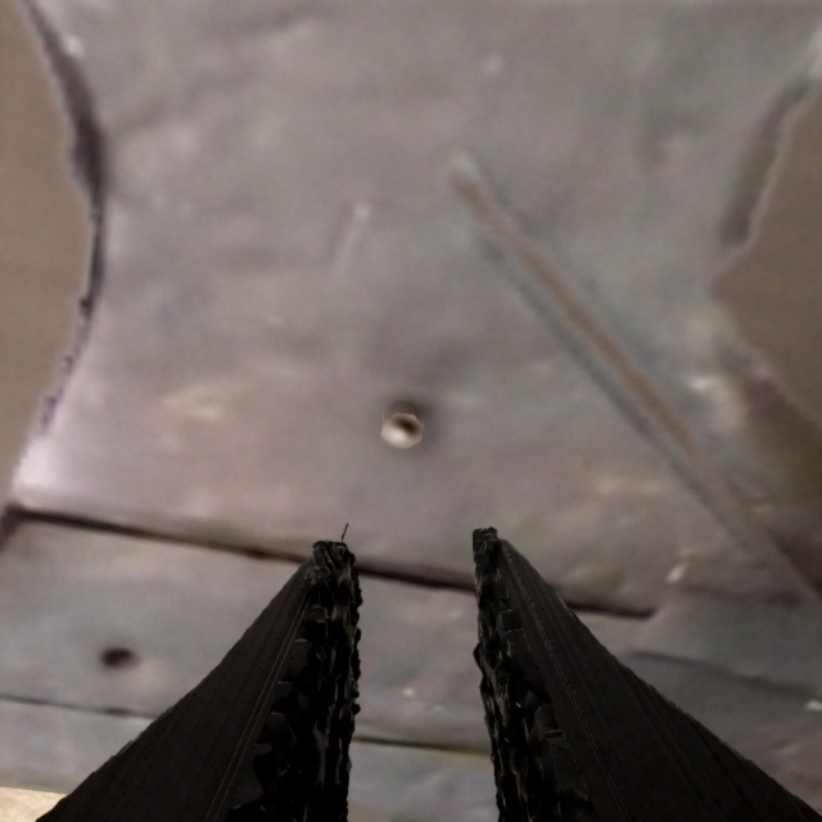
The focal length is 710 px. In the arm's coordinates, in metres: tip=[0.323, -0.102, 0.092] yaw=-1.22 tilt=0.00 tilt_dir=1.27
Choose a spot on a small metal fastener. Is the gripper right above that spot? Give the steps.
Small metal fastener: pixel (406, 428)
Going straight down, the gripper lands at: (410, 429)
Gap right in the picture ≈ -0.001 m
Gap up in the picture ≈ 0.000 m
Picture right, in the arm's axes = (cos(yaw), sin(yaw)) = (cos(-1.22), sin(-1.22)) = (0.344, -0.939)
Picture up, in the arm's axes = (-sin(yaw), cos(yaw)) = (0.939, 0.344)
Move = gap right × picture right + gap up × picture up = -0.001 × (0.344, -0.939) + 0.000 × (0.939, 0.344) = (0.000, 0.001) m
Goal = tip + move = (0.323, -0.102) + (0.000, 0.001) = (0.323, -0.101) m
Length of the move = √(0.000² + 0.001²) = 0.001 m
Lined up (within 0.02 m)? 0.001 < 0.02, so yes
